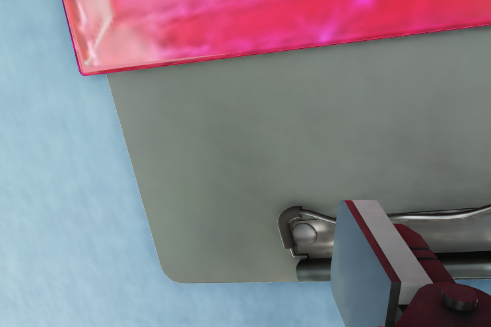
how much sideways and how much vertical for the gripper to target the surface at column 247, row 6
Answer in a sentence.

You'd go 2.9 cm right and 2.9 cm up.

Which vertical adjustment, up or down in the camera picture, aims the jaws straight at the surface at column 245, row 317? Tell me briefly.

Down, in its own frame.

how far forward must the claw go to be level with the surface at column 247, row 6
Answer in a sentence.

That'd be 13.0 cm.

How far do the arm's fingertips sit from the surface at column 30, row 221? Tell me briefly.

Around 21.7 cm to the surface at column 30, row 221.

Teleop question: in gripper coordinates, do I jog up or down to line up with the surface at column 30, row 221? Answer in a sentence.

It's down.

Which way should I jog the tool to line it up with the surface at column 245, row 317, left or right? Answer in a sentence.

It's right for the surface at column 245, row 317.

